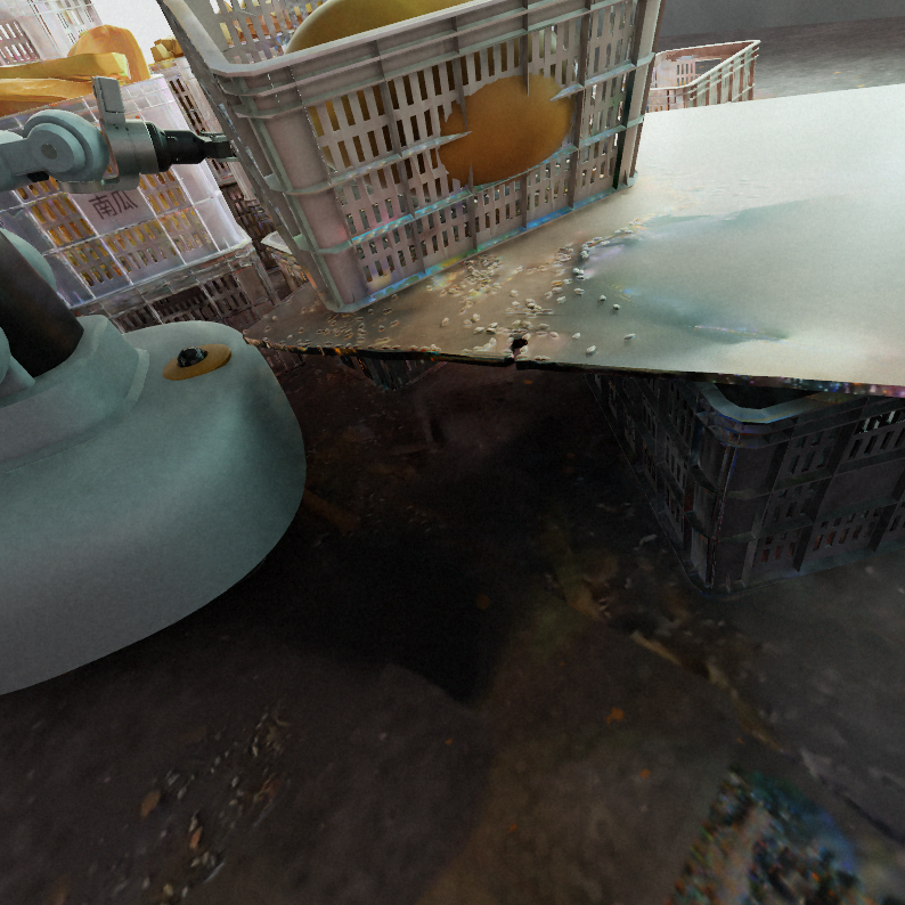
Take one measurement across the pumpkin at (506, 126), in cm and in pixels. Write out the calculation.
Physical size ~ 11.2 cm
Edge pixels: (494, 81), (520, 173)
Size in the image = sqrt((520 - 494)**2 + (173 - 81)**2) = 96 px
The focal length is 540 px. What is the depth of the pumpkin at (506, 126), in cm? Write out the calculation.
Depth = focal length * physical size / size in the image = 540 * 11.2 / 96 = 63.0 cm
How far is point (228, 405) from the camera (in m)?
0.713
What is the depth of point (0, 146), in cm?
74.5
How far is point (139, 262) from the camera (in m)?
1.012
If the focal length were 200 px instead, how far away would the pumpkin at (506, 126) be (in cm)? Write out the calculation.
Depth = focal length * physical size / size in the image = 200 * 11.2 / 96 = 23.3 cm
